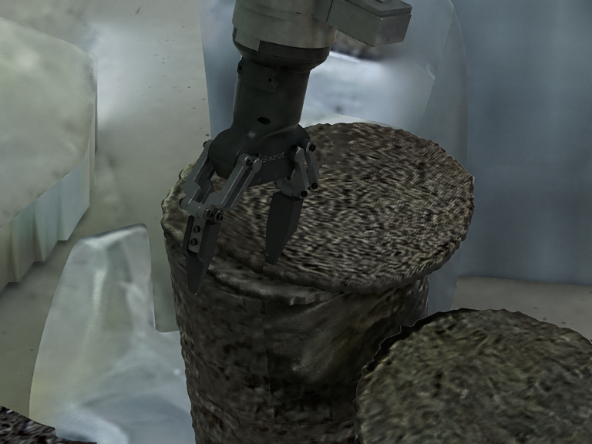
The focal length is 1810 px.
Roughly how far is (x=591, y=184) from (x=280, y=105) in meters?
1.636

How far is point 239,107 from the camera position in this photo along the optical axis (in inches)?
50.65

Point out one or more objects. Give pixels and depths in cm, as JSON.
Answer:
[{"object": "dark rough cylinder", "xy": [277, 368], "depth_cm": 140.6}]

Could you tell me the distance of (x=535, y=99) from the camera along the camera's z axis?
9.069ft

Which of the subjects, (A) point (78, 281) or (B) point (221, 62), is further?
(B) point (221, 62)

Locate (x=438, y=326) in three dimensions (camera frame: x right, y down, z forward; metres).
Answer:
(0.105, 0.077, 1.327)

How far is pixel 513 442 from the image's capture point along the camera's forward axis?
4.024ft

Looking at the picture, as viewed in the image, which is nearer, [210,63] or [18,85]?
[210,63]

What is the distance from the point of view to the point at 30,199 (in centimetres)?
292.6

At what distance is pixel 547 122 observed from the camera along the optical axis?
2785 millimetres

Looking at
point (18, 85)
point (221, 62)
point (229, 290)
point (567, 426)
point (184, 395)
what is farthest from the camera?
point (18, 85)

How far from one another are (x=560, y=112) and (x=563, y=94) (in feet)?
0.112

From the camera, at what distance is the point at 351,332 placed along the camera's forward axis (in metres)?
1.400

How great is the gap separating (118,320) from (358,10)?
124.6 cm

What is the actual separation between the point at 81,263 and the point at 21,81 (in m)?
0.827

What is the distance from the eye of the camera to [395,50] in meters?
2.350

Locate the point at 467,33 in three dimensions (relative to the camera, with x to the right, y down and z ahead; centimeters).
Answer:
(25.7, -28.3, 271.4)

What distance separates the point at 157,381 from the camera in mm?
2348
